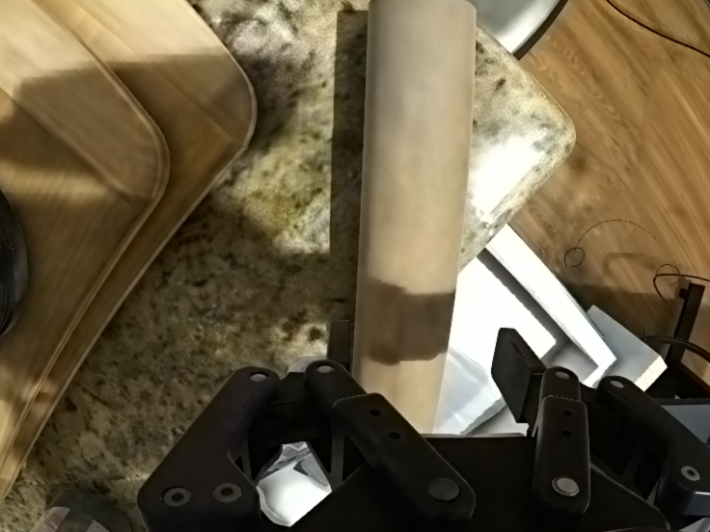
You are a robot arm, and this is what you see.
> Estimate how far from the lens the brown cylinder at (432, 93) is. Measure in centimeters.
15.3 centimeters from the camera.
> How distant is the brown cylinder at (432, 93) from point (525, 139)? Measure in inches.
roughly 3.0 inches
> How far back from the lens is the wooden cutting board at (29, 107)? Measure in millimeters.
155 millimeters.
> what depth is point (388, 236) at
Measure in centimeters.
About 17.1 centimeters from the camera.
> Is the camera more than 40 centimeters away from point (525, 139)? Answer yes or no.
no
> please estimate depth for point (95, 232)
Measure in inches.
Point (95, 232) sits about 6.8 inches away.
